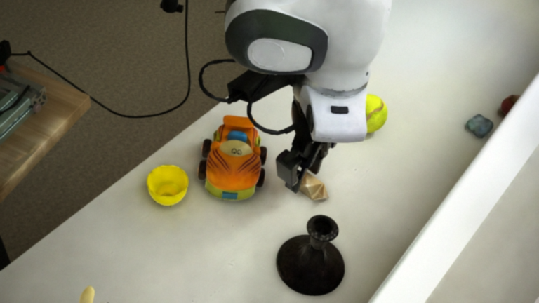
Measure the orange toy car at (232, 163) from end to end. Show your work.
True span ~ 12.8 cm
Endpoints: (228, 199), (238, 116)
Apparent span = sqrt((238 - 228)**2 + (199 - 116)**2) = 84 px
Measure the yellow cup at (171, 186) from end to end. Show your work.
True span ~ 5.9 cm
Endpoints: (147, 178), (186, 191)
Apparent span = sqrt((186 - 147)**2 + (191 - 178)**2) = 41 px
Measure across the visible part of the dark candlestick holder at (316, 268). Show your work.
True span ~ 9.3 cm
Endpoints: (275, 262), (339, 251)
Apparent span = sqrt((339 - 275)**2 + (262 - 251)**2) = 65 px
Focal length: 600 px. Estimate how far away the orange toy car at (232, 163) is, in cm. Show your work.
Depth = focal length * true span / apparent span = 600 * 12.8 / 84 = 91.4 cm
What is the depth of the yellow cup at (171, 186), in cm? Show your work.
Depth = focal length * true span / apparent span = 600 * 5.9 / 41 = 86.3 cm
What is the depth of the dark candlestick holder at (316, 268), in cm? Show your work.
Depth = focal length * true span / apparent span = 600 * 9.3 / 65 = 85.8 cm
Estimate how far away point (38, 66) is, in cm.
223.2
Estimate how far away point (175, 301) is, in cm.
77.0
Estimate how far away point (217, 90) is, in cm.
226.2
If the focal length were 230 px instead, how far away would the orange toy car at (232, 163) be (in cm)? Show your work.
Depth = focal length * true span / apparent span = 230 * 12.8 / 84 = 35.0 cm
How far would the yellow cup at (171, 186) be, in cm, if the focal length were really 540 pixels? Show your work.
Depth = focal length * true span / apparent span = 540 * 5.9 / 41 = 77.7 cm
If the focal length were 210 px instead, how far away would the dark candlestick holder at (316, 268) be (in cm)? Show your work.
Depth = focal length * true span / apparent span = 210 * 9.3 / 65 = 30.0 cm
